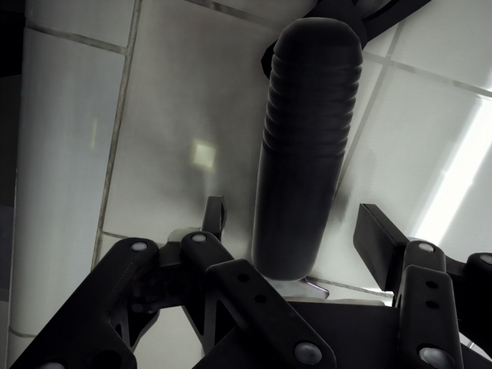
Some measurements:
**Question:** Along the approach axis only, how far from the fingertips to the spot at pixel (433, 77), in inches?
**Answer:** 0.2 inches.

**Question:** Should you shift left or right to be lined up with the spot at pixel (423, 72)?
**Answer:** Right.

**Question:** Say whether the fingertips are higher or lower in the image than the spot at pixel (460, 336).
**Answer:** Higher.

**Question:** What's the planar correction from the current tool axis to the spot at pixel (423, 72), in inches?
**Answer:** 2.2 inches right; 2.5 inches up.

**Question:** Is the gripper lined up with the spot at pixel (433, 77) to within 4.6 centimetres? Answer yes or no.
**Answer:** No.

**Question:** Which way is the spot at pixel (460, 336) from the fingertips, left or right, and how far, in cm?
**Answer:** 10.3 centimetres right.

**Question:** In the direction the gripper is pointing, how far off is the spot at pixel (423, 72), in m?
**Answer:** 0.005 metres.

